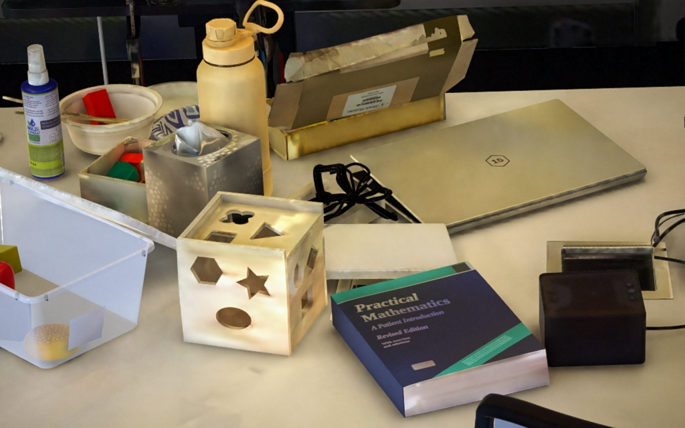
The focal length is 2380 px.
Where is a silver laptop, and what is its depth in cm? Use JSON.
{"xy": [524, 144], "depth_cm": 330.4}
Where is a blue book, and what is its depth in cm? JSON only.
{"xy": [435, 334], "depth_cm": 280.1}
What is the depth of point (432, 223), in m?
3.11
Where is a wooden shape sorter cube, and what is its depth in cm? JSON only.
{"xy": [218, 284], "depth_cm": 285.2}
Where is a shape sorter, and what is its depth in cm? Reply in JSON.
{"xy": [287, 222], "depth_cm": 289.9}
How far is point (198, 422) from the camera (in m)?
2.73
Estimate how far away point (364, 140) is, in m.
3.42
